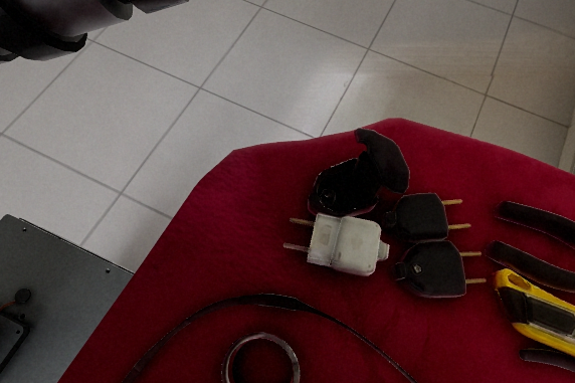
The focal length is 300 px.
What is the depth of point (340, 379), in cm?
18.6
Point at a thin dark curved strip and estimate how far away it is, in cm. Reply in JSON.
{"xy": [261, 301], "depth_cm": 19.2}
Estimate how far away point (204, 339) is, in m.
0.190
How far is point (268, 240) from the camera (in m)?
0.212
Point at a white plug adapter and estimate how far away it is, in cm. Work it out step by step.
Position in the image: (330, 244)
Endpoints: (331, 268), (343, 217)
Size in the image = sqrt((343 - 331)**2 + (268 - 217)**2) = 52 px
Real size ~ 3.5 cm
Distance from the camera = focal length * real size / size in the image = 300 * 3.5 / 52 = 20.2 cm
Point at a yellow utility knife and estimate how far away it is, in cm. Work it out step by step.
Position in the image: (555, 333)
Endpoints: (544, 343), (565, 301)
Size in the image = sqrt((565 - 544)**2 + (343 - 301)**2) = 47 px
Real size ~ 3.0 cm
Distance from the camera = focal length * real size / size in the image = 300 * 3.0 / 47 = 19.1 cm
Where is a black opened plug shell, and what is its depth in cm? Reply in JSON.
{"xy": [355, 190], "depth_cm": 22.0}
